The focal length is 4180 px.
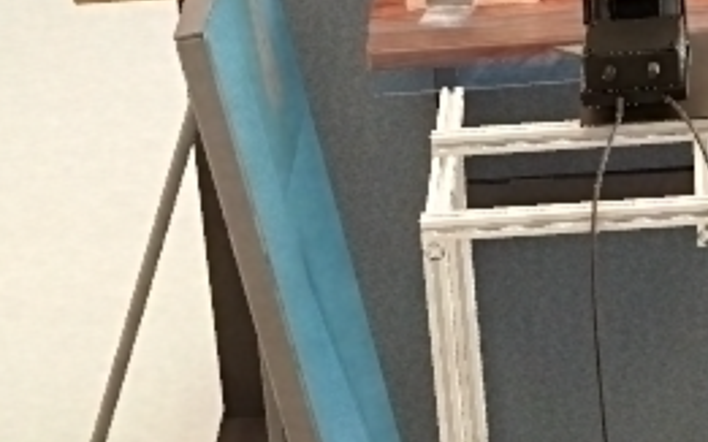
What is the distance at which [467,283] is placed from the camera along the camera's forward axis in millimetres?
3986

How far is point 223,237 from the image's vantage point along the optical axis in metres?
5.157

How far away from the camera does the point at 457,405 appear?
3.705 metres

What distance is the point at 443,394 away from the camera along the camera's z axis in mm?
3702

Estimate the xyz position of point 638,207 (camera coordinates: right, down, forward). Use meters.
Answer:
(0.247, -0.012, 3.626)

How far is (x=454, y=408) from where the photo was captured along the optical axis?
3.706m

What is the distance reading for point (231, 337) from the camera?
520.6cm

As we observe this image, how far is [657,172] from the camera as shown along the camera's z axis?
15.035 ft

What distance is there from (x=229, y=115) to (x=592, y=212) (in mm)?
576

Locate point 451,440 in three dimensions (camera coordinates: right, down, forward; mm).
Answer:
(87, 196, 3725)

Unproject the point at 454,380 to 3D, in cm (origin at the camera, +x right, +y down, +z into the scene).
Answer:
(8.9, 14.2, 369.7)

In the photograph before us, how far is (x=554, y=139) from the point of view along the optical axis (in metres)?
3.838

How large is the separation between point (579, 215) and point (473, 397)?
448 mm

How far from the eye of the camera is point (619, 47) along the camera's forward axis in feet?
12.474

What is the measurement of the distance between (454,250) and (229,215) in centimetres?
26.2

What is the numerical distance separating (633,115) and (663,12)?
12.6 cm
